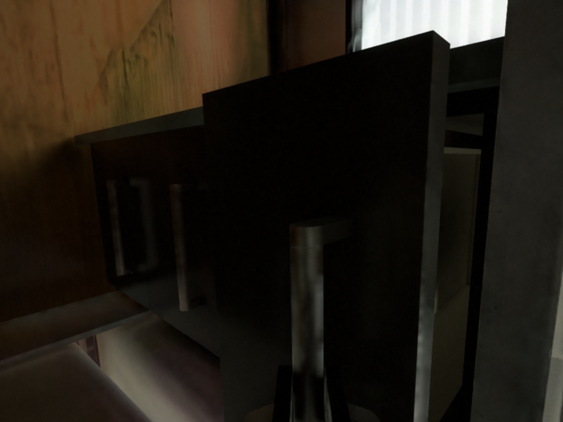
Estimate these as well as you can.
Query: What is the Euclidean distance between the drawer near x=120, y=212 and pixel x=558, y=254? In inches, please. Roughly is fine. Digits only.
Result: 26
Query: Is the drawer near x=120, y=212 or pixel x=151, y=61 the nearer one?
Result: drawer near x=120, y=212
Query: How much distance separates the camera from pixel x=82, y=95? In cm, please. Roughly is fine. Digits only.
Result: 81
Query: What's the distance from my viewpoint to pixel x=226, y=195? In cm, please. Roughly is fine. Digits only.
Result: 22
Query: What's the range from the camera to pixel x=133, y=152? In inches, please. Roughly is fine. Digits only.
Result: 23
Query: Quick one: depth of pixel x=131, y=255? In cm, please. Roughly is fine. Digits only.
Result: 65
